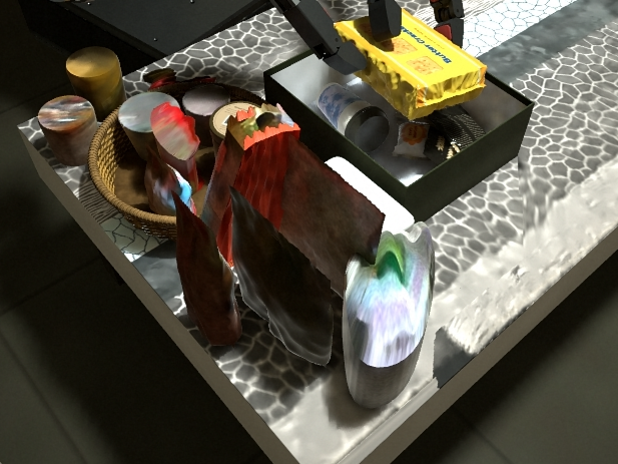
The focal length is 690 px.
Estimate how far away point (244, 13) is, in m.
1.48
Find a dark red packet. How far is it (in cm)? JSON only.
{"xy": [193, 256], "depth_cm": 80.8}
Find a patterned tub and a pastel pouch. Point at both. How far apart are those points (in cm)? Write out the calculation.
Patterned tub: at (63, 117), depth ≈ 109.2 cm
Pastel pouch: at (396, 330), depth ≈ 82.8 cm
Gap across the image ≈ 59.1 cm
Depth gap = 109.2 - 82.8 = 26.4 cm
Total distance = sqrt(gap across the image^2 + depth gap^2) = sqrt(59.1^2 + 26.4^2) = 64.7 cm
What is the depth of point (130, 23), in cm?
141.5
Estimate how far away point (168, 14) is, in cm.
143.9
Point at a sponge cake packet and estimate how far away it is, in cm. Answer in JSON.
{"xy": [406, 139], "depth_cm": 114.1}
